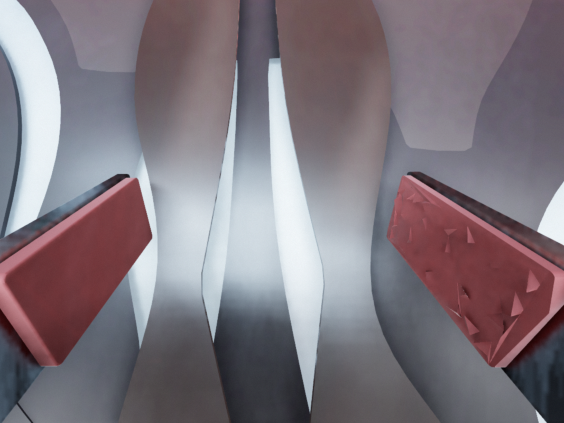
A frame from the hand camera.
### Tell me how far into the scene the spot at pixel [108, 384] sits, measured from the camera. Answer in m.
0.081

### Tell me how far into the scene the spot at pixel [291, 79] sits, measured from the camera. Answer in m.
0.087

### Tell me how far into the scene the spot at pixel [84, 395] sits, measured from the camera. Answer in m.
0.080

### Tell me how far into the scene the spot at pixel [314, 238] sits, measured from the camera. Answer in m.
0.095

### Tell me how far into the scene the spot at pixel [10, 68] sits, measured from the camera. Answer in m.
0.088

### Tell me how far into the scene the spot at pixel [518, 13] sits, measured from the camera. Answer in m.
0.108

